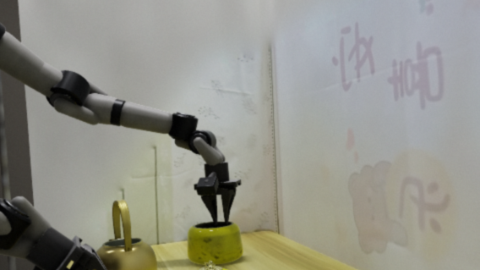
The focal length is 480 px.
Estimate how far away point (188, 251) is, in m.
1.111
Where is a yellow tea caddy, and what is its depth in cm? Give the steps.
Location: (200, 237)
Opposite edges: (187, 243), (241, 241)
Size in the image = sqrt((241 - 187)**2 + (243 - 241)**2) = 54 px
Real size ~ 12.5 cm
Distance from the camera = focal length * real size / size in the image = 480 * 12.5 / 54 = 111.1 cm
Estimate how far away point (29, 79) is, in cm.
107.0
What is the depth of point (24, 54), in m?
1.052
